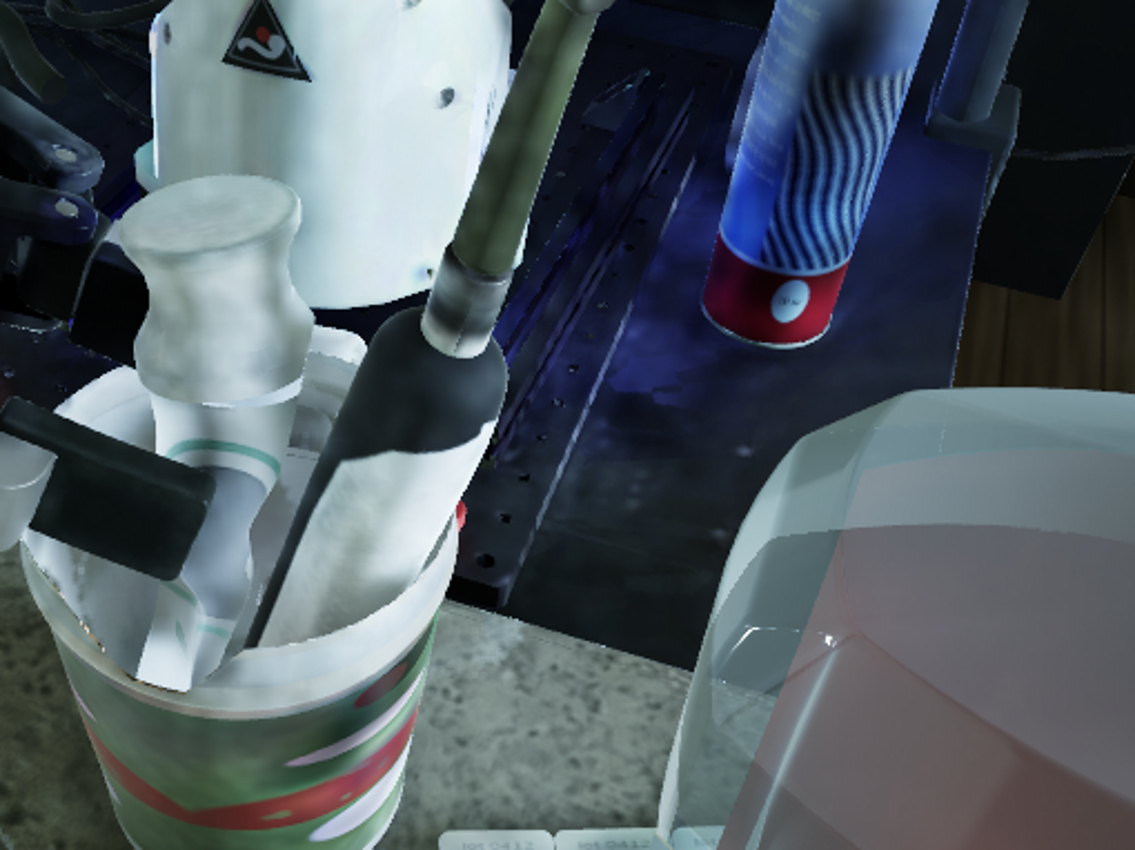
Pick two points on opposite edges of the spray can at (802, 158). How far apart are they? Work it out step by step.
Real size ≈ 6.3 cm
Endpoints: (741, 138), (876, 183)
Apparent size = √((876 − 741)² + (183 − 138)²) = 142 px
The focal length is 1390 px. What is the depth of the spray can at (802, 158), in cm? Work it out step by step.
Distance = focal length × real size / apparent size = 1390 × 6.3 / 142 = 61.7 cm
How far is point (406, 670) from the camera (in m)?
0.29
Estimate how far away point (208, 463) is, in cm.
25.1
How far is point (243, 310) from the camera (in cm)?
23.5
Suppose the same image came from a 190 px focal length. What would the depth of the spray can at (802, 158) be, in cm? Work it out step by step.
Distance = focal length × real size / apparent size = 190 × 6.3 / 142 = 8.4 cm
